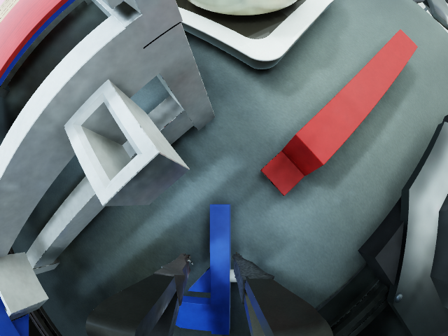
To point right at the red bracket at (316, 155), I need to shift 64mm to the right and 67mm up.
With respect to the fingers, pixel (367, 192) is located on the right.
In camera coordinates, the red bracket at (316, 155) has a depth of 122mm.
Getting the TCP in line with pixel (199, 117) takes 10mm to the left and 86mm up.
